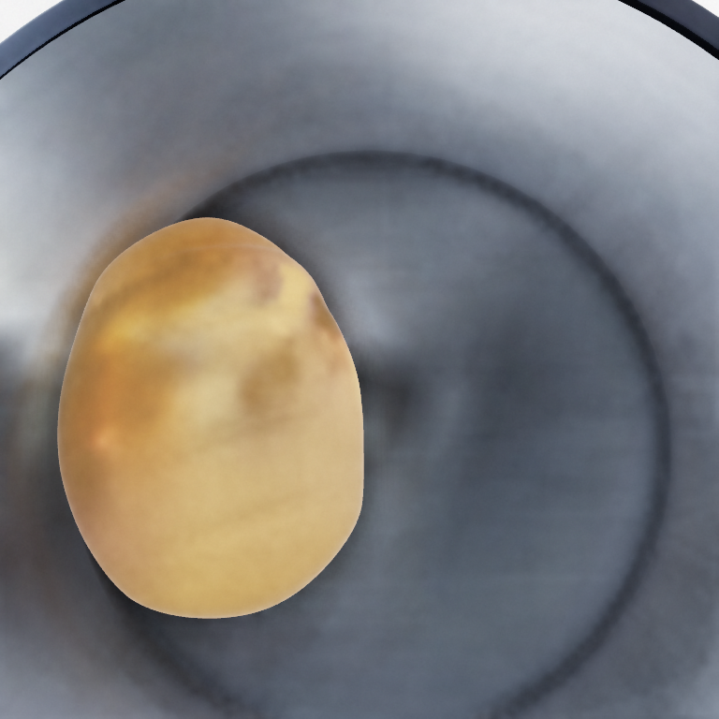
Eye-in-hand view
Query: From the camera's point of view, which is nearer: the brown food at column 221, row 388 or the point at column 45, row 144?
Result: point at column 45, row 144
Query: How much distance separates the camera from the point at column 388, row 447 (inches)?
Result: 7.4
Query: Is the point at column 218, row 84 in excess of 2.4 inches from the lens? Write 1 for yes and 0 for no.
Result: 1
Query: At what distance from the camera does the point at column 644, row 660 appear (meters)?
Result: 0.166
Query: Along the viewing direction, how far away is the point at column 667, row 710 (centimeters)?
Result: 15.0
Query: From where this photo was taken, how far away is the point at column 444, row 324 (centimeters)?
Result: 18.8
